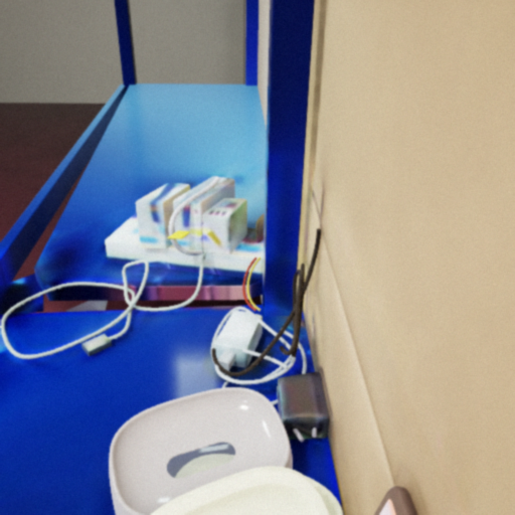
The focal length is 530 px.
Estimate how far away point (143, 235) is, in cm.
67.1
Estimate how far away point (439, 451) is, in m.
0.217
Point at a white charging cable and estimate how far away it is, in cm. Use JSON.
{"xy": [279, 372], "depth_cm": 49.9}
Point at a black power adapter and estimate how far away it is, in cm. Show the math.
Pixel: (307, 397)
Edge pixels: (297, 375), (308, 438)
Apparent size = √((308 - 297)² + (438 - 375)²) = 64 px
Actual size ≈ 5.8 cm
Depth = focal length · actual size / apparent size = 530 · 5.8 / 64 = 48.0 cm
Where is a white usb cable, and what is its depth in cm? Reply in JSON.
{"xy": [92, 346], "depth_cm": 55.6}
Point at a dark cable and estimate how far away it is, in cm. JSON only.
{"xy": [240, 374], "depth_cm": 50.1}
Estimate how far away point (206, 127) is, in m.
1.248
